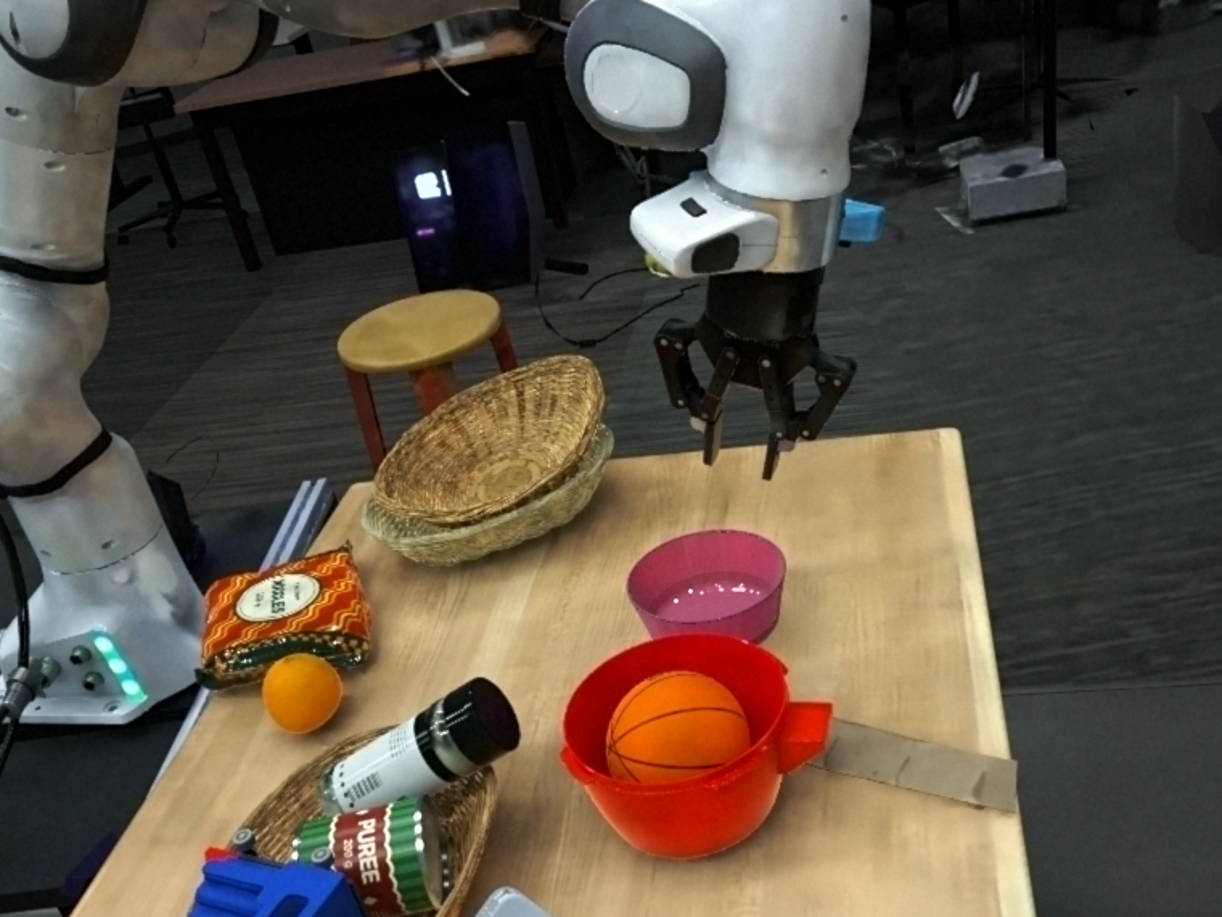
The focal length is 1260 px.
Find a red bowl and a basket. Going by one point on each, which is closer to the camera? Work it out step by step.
Red bowl: pixel (695, 813), depth ≈ 70.7 cm
Basket: pixel (473, 493), depth ≈ 112.9 cm
Depths: 70.7 < 112.9
Closer to the camera: red bowl
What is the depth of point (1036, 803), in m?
2.058
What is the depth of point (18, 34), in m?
0.811
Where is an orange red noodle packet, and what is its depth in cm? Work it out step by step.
Location: (304, 596)
Edge pixels: (201, 646), (366, 599)
Span in the image = sqrt((366 - 201)^2 + (646 - 599)^2) = 172 px
Physical span ≈ 13.0 cm
Depth = focal length * physical span / span in the image = 1260 * 13.0 / 172 = 95.2 cm
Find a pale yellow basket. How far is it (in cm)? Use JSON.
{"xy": [494, 533], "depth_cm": 104.8}
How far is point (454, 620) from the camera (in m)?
1.015
